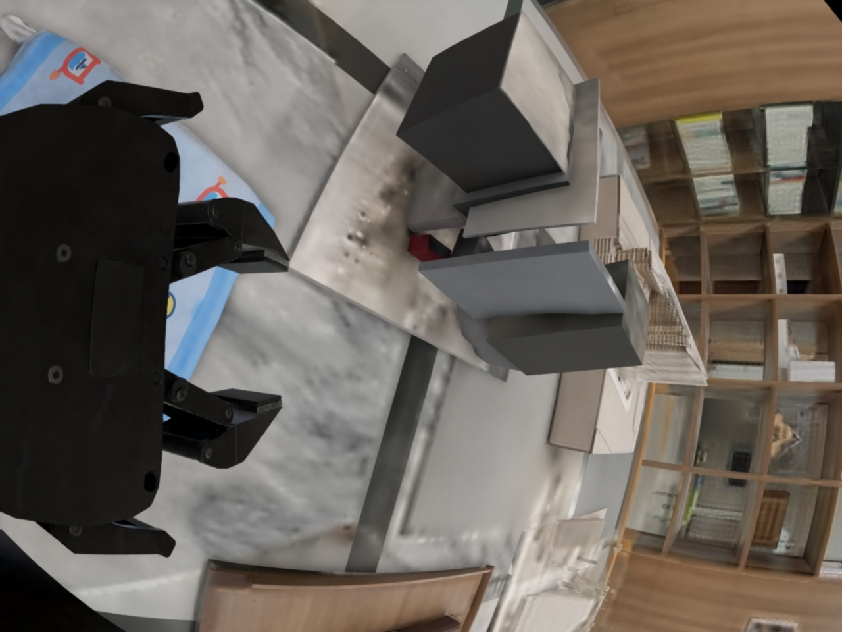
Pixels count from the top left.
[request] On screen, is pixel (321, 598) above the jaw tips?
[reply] No
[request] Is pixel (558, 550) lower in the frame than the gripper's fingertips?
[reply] Yes
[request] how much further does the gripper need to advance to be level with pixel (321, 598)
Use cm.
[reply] 15.9 centimetres
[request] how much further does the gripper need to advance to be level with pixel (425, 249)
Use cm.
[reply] 20.9 centimetres
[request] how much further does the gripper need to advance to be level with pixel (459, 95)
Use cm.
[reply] 7.1 centimetres
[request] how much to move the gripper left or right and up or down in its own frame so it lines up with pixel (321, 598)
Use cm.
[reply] 5.0 centimetres to the left and 26.7 centimetres down
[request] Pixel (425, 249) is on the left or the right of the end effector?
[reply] Right
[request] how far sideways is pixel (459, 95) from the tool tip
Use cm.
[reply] 9.0 centimetres to the right
